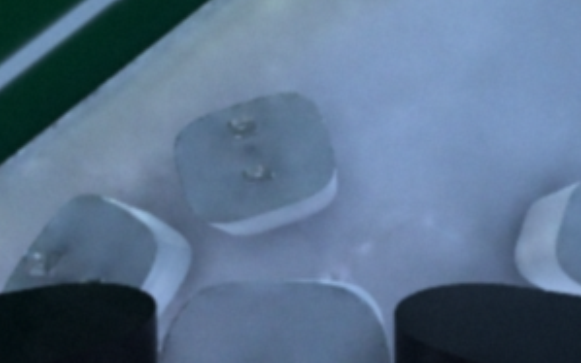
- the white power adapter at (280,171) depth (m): 0.192
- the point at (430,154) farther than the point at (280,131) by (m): 0.043
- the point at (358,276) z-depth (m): 0.233
